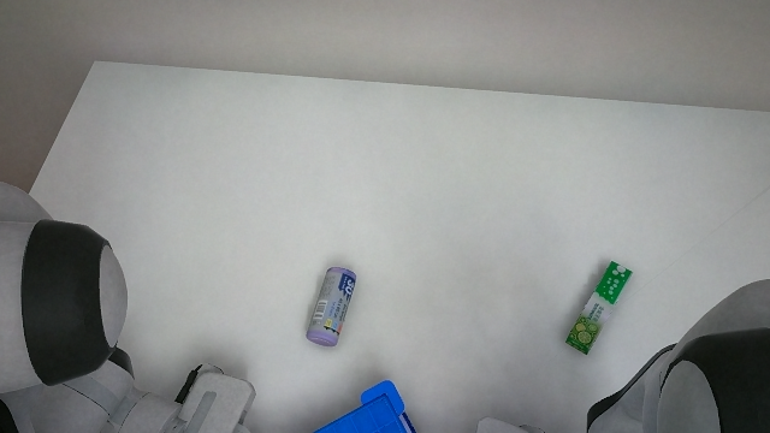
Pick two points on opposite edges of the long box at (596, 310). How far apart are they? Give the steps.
True size ≈ 14.4 cm
Edges: (575, 348), (622, 267)
Size in the image = √((622 − 575)² + (348 − 267)²) = 94 px
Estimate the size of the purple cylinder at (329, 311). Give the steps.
True size ≈ 11.7 cm
Edges: (319, 345), (343, 268)
Size in the image = √((343 − 319)² + (345 − 268)²) = 81 px
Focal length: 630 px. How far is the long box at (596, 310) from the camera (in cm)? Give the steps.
Depth = focal length × true size / size in the image = 630 × 14.4 / 94 = 96.5 cm
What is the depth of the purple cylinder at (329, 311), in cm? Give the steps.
Depth = focal length × true size / size in the image = 630 × 11.7 / 81 = 91.0 cm
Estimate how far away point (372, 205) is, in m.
1.041
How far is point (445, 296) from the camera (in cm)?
95.4
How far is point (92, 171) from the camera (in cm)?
111.1
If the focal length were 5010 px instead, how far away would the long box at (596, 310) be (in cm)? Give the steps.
Depth = focal length × true size / size in the image = 5010 × 14.4 / 94 = 767.5 cm
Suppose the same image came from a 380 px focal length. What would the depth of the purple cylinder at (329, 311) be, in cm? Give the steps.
Depth = focal length × true size / size in the image = 380 × 11.7 / 81 = 54.9 cm
